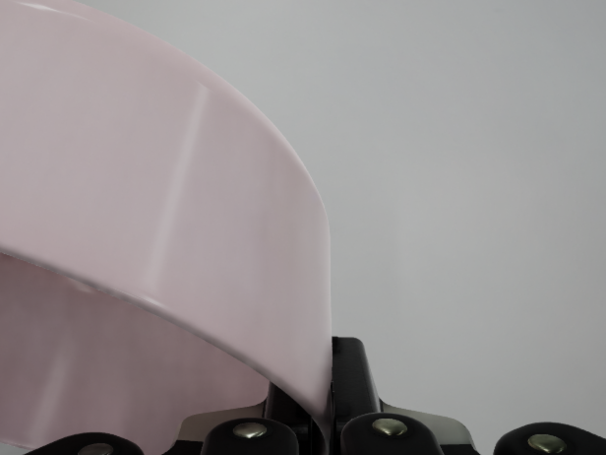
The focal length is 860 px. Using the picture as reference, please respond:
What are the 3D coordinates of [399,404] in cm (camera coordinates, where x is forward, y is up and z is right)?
(24.7, -5.1, 2.8)

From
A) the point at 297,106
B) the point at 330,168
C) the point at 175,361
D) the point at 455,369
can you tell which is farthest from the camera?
the point at 297,106

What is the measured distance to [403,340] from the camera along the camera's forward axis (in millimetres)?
264

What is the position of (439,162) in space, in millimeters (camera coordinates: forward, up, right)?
(325, 24, 52)

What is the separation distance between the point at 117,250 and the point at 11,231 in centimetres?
1.2

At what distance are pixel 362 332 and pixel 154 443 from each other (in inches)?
3.60

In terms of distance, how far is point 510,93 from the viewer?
1.189 ft

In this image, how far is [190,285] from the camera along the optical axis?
0.339 ft

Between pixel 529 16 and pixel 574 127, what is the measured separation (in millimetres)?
84

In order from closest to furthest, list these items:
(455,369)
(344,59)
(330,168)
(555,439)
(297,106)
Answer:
(555,439)
(455,369)
(330,168)
(297,106)
(344,59)

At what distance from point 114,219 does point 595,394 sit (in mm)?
197

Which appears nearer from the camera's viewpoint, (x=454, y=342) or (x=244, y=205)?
(x=244, y=205)

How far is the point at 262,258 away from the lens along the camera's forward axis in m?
0.116

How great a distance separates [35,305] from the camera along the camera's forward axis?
19.9cm

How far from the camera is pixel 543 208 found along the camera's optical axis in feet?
1.027

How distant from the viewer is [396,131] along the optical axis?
1.103ft

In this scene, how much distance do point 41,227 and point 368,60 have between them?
0.289 metres

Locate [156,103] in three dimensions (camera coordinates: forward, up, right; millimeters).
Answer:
(114, 16, -19)

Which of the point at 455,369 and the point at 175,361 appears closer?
the point at 175,361

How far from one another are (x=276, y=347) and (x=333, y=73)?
26.0 centimetres

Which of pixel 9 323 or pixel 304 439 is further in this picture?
pixel 9 323

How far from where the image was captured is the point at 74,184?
100mm

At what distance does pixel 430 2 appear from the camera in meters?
0.408
